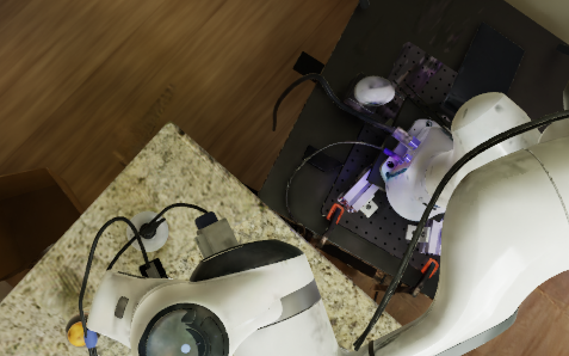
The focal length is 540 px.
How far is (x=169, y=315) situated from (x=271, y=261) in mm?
104

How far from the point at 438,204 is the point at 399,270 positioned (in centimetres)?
57.1

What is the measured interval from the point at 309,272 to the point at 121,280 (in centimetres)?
19.8

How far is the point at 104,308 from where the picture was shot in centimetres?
54.5

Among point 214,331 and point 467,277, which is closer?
point 214,331

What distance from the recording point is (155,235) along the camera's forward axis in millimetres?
868

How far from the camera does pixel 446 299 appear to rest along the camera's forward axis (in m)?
0.47

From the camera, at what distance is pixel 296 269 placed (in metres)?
0.48

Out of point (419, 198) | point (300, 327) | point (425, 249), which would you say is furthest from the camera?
point (425, 249)

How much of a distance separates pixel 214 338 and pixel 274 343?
0.07 meters

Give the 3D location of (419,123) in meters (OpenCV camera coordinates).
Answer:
(0.292, -0.117, 1.199)

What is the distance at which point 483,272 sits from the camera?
0.44 metres

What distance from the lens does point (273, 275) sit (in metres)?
0.47

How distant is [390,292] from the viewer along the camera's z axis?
19.73 inches

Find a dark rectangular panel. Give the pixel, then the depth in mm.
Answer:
[482,62], 1320 mm

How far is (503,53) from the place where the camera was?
4.411 feet

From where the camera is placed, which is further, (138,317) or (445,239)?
(445,239)

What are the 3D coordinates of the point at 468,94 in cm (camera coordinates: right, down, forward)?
(42.7, -19.2, 129.1)
